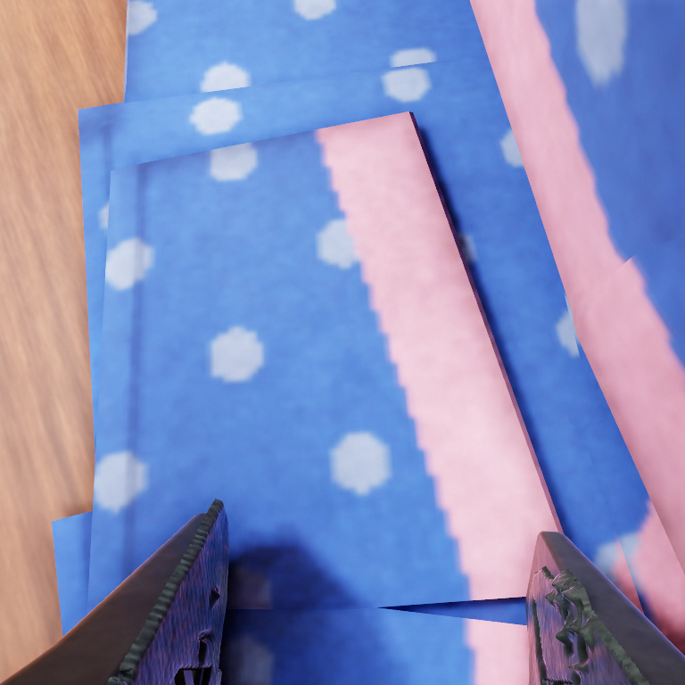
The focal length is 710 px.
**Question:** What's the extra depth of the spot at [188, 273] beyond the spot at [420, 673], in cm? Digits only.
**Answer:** 2.2

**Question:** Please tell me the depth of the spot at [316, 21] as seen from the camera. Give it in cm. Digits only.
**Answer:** 13.9

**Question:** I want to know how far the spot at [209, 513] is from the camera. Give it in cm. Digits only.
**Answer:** 8.7

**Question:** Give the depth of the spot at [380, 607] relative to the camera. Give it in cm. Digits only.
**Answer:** 10.0

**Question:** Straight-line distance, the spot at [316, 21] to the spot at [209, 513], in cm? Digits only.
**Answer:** 9.9

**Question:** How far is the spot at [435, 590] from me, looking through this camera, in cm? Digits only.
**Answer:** 9.8

